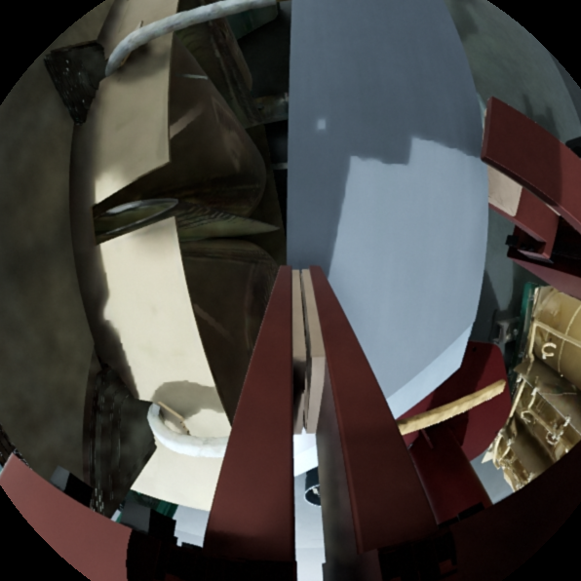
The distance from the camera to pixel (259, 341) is 3.7 centimeters.
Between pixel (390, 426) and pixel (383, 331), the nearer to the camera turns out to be pixel (390, 426).
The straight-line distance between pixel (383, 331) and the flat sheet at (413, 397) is 3.9 centimeters.
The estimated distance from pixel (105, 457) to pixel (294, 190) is 18.1 centimeters.
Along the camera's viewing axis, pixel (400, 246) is 7.2 centimeters out.
